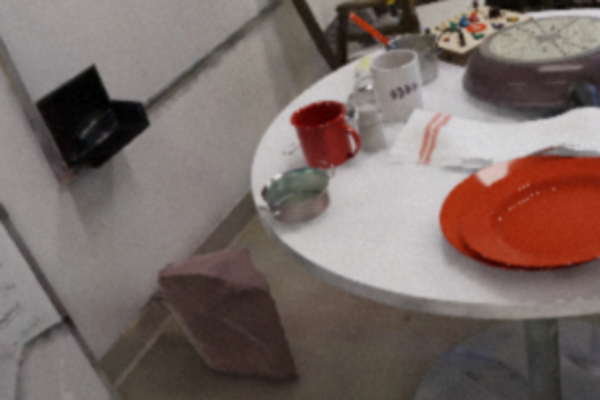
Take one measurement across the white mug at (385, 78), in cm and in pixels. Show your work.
Physical span ≈ 12.1 cm
Endpoints: (382, 53), (392, 122)
Apparent span = √((392 - 382)² + (122 - 53)²) = 70 px
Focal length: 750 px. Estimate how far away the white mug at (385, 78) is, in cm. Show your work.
Depth = focal length × physical span / apparent span = 750 × 12.1 / 70 = 129.6 cm
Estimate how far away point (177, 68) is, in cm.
209.2
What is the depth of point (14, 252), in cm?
163.0
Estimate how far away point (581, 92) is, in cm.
114.5
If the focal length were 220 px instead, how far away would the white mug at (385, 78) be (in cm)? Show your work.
Depth = focal length × physical span / apparent span = 220 × 12.1 / 70 = 38.0 cm
